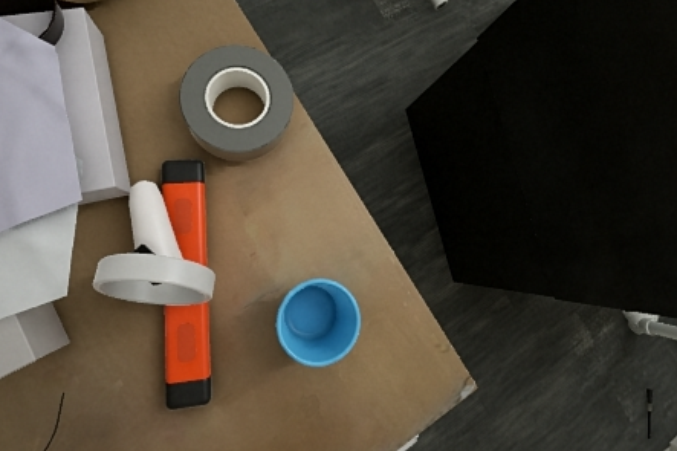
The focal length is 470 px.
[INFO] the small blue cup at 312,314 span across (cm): 7.6
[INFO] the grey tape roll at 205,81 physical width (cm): 11.0
